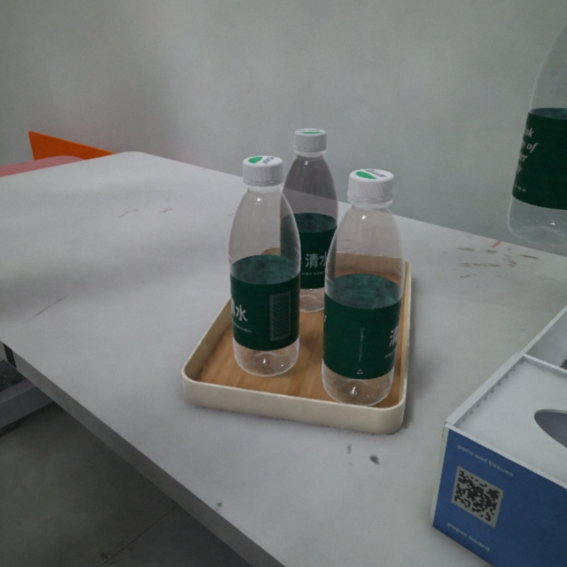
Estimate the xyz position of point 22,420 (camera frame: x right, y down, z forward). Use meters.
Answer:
(-0.594, 0.312, 1.215)

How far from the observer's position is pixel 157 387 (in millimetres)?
470

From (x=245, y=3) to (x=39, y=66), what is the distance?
0.96m

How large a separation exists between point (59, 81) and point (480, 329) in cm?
160.8

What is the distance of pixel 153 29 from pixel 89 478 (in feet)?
3.45

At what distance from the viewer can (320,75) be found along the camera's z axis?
3.447ft

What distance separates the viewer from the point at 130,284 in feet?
2.13

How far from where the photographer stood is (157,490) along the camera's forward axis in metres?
1.03

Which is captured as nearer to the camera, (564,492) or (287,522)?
(564,492)

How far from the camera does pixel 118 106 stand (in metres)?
1.53

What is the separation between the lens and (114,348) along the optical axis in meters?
0.53

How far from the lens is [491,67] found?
0.84 metres

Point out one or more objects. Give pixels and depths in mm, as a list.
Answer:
- clear water bottle [359,252]: 377 mm

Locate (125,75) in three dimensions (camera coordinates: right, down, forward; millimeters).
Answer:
(-433, -568, 1458)

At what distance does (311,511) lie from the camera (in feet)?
1.16

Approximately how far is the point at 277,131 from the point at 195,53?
0.973 ft

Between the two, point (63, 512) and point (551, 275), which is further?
point (63, 512)

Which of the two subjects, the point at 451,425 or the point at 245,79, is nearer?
the point at 451,425
